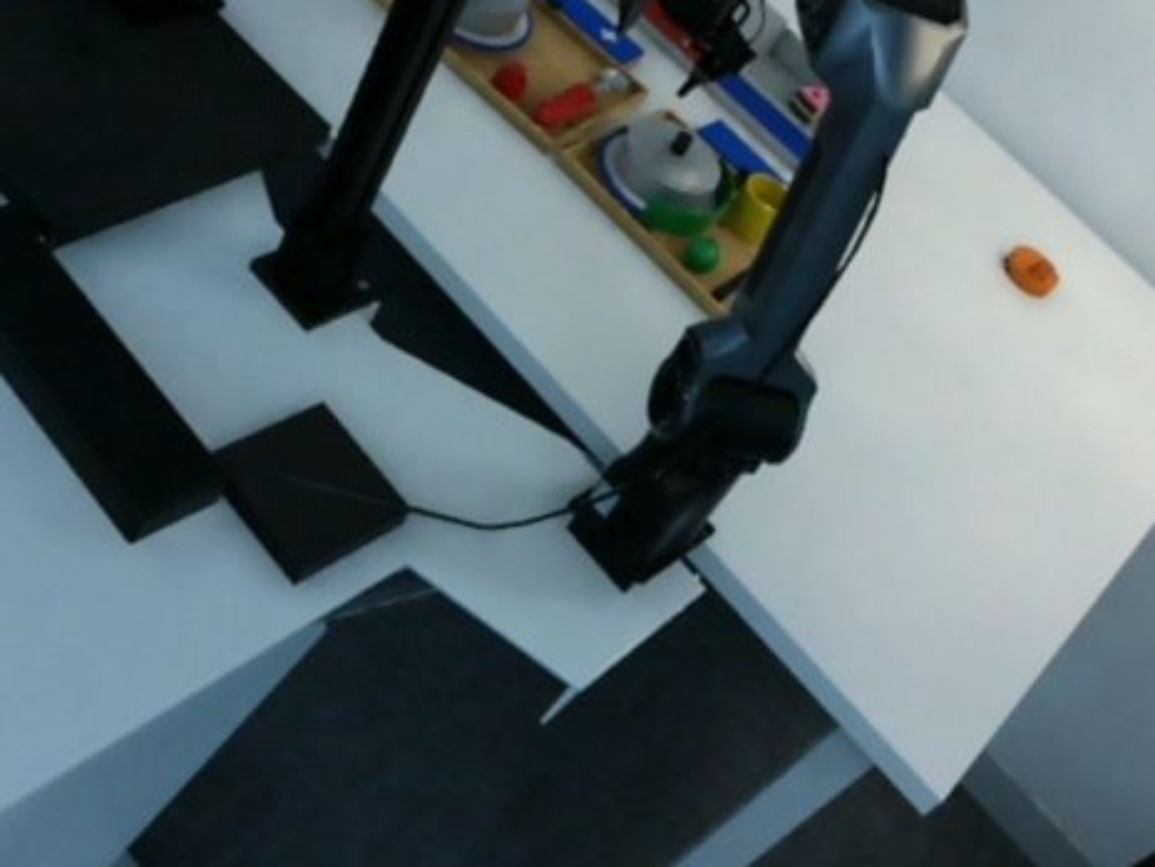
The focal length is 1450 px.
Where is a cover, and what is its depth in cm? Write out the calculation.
Pixel: (689, 165)
Endpoints: (623, 137), (710, 195)
Size in pixels = √((710 - 623)² + (195 - 137)²) = 105 px
True size ≈ 9.3 cm
Distance = focal length · true size / size in pixels = 1450 · 9.3 / 105 = 128.4 cm
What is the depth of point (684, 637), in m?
1.996
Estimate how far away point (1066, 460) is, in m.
1.359
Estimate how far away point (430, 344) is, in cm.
213.8
